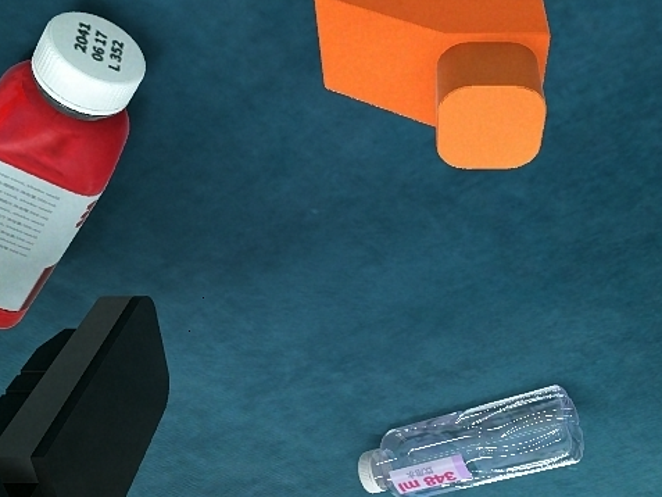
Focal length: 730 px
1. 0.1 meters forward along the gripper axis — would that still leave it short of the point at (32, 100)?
yes
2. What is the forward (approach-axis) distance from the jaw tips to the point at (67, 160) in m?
0.19 meters
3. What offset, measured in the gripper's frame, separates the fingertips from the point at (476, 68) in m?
0.01 meters to the right / 0.02 meters up / 0.08 meters forward
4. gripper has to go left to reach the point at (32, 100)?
yes
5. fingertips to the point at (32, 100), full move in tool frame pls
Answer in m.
0.16 meters to the left / 0.02 meters down / 0.19 meters forward
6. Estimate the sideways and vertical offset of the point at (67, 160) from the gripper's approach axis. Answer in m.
0.15 meters to the left / 0.05 meters down
